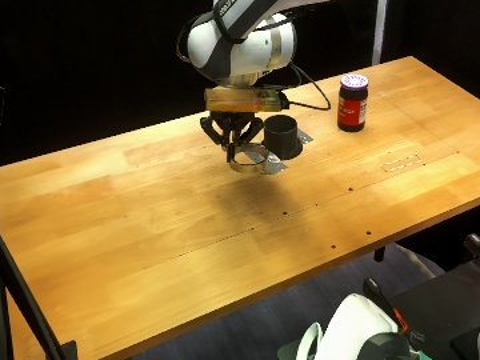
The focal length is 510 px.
Work out how far the white curved band near column 312, row 330 is from the camera's viewpoint. (in cm)
approx. 80.5 cm
Work out how far the tape roll is from the camera's viewpoint. (in cm)
approx. 104.1 cm
Work out how far the dark jar near column 347, row 99 is from the camera's viewpoint. (in cm)
approx. 120.4 cm
How wide is the dark jar near column 347, row 99 from the gripper's point of view? (in cm)
approx. 7.1 cm
